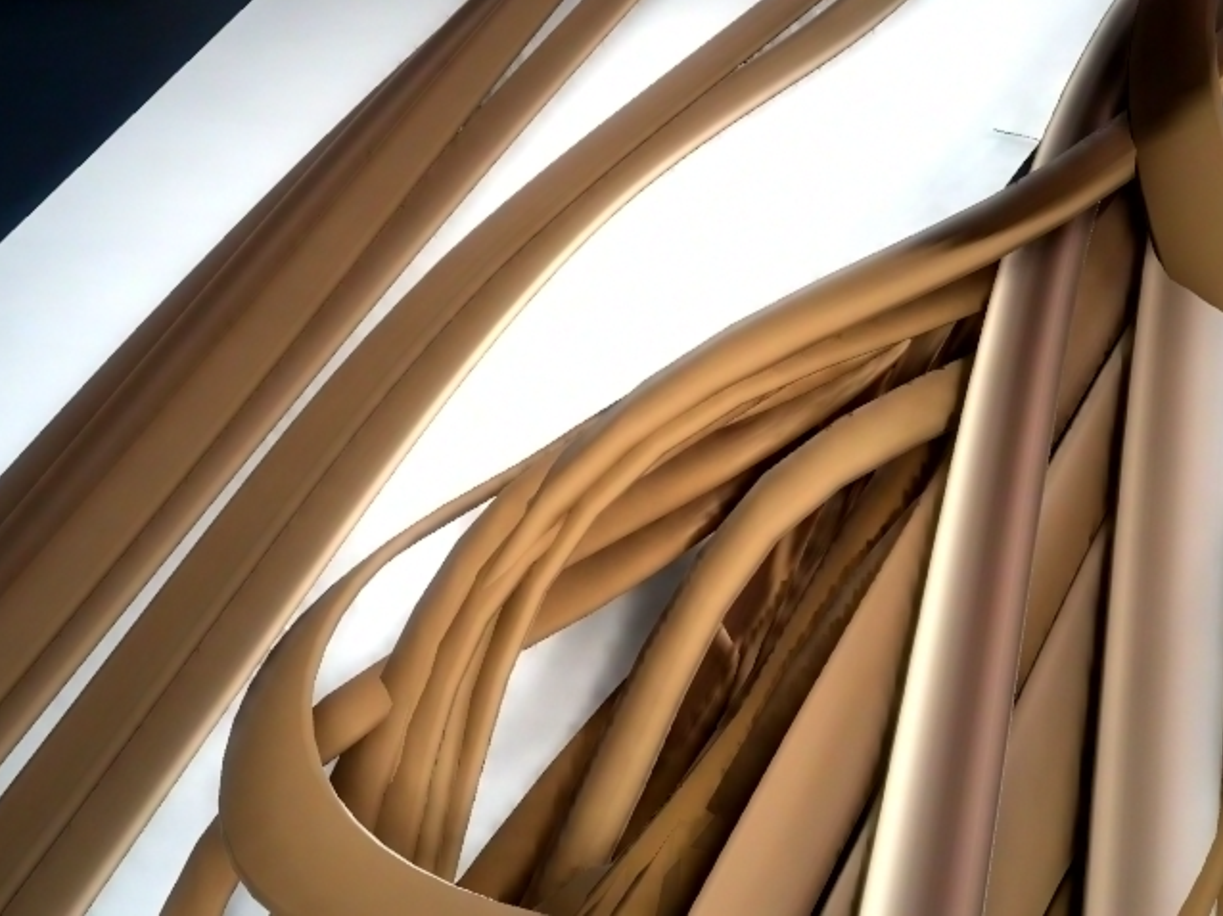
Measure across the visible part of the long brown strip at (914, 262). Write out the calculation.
True span ~ 13.3 cm
Edge pixels: (529, 505), (1129, 128)
Apparent span = sqrt((1129 - 529)**2 + (505 - 128)**2) = 709 px
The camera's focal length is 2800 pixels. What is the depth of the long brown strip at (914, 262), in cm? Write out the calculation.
Distance from the camera = focal length * true span / apparent span = 2800 * 13.3 / 709 = 52.5 cm
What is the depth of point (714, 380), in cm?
50.3
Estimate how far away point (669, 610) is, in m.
0.489
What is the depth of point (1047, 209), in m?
0.511
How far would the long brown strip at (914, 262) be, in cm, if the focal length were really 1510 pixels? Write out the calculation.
Distance from the camera = focal length * true span / apparent span = 1510 * 13.3 / 709 = 28.3 cm
